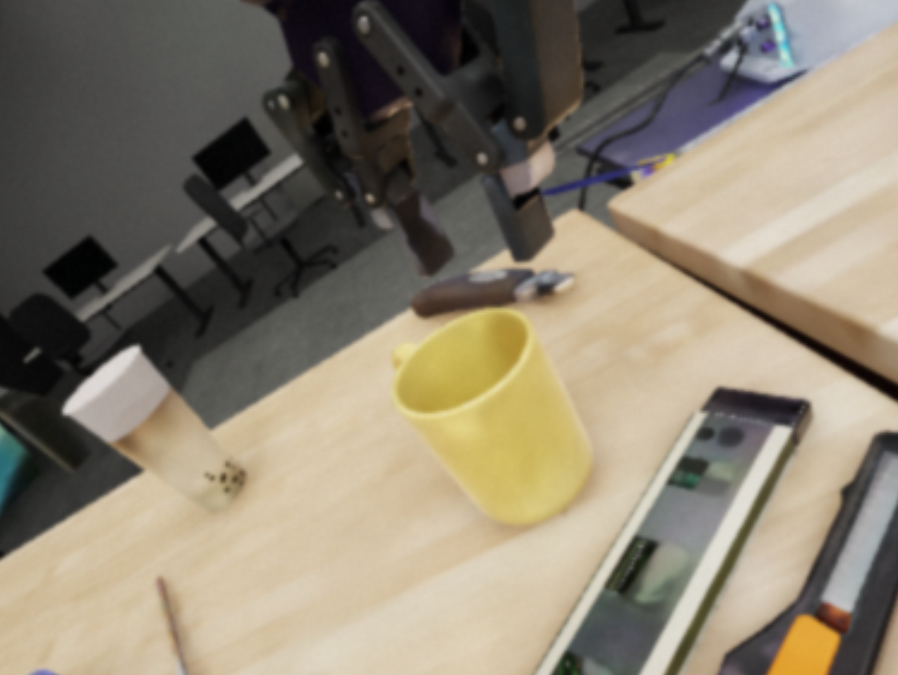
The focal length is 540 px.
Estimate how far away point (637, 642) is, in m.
0.224
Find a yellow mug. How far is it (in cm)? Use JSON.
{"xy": [495, 414], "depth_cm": 26.5}
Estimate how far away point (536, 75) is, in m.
0.156
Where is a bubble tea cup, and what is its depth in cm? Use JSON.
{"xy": [152, 435], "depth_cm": 46.9}
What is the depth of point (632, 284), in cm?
42.9
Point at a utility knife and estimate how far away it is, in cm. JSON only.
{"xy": [848, 620], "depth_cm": 19.3}
